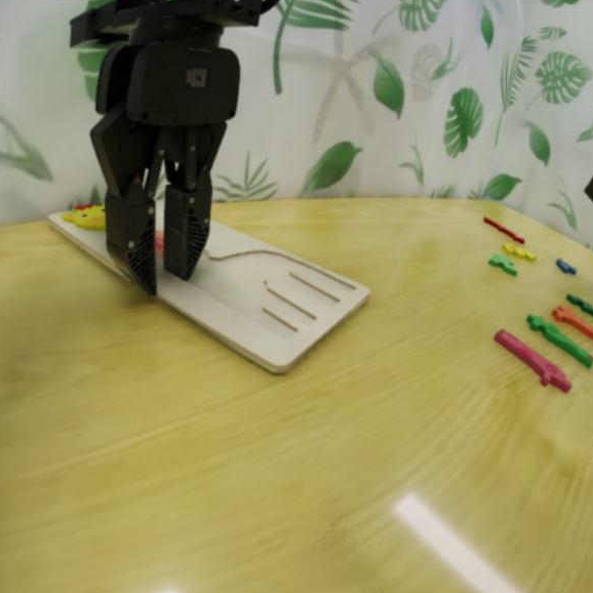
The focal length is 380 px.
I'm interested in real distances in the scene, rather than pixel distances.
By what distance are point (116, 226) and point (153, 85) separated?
3.54 inches

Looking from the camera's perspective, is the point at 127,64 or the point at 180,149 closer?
the point at 127,64

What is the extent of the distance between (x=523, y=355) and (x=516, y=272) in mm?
202

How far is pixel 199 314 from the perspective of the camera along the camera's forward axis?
0.809 feet

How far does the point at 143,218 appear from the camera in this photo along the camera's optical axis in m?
0.22

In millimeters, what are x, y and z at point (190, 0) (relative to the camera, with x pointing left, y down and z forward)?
(56, -149, 148)

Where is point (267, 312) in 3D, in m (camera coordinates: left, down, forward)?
(0.020, 0.011, 0.266)

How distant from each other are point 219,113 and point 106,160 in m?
0.07

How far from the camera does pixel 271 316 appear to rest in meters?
0.26

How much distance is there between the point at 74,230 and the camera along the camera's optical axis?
12.60 inches

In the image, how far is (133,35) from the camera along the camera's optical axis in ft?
0.55

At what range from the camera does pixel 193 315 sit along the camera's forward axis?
244 millimetres

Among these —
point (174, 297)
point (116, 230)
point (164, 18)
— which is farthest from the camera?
point (174, 297)

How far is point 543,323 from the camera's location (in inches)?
12.64

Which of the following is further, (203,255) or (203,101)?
(203,255)

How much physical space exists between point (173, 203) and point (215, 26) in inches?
4.89

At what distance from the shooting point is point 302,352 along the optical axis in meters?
0.23
